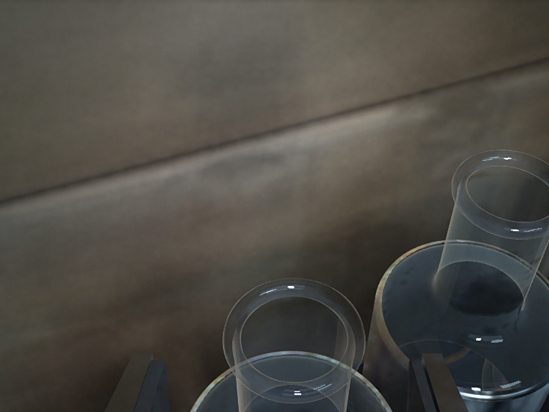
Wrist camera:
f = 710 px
**Question:** Looking at this photo, is the spot at (91, 68) farther from the camera than the spot at (507, 70)? (Y/N)
**Answer:** N

**Question:** What's the distance from my viewpoint to the spot at (45, 196)? In centimeters, please. Use a full sentence.
**Answer:** The depth of the spot at (45, 196) is 18.6cm.

**Question:** The spot at (77, 154) and the spot at (480, 111): which of them is farther from the lens? Use a full sentence.
**Answer:** In terms of distance to the camera, between the spot at (77, 154) and the spot at (480, 111) the larger belongs to the spot at (480, 111).

**Question:** What is the distance between the camera and the spot at (44, 318)? In centimeters, please. Use a full sentence.
**Answer:** Measured from the camera, the spot at (44, 318) is 21.8cm away.

**Question:** From the camera, how far is the spot at (182, 83)? In centimeters, please. Use a full sentence.
**Answer:** In camera coordinates, the spot at (182, 83) has a depth of 17.3cm.

**Question:** What's the spatial distance between the spot at (182, 83) and the spot at (77, 154)? In centimeters, please. Use a full sentence.
**Answer:** The straight-line distance between the spot at (182, 83) and the spot at (77, 154) is 3.2cm.

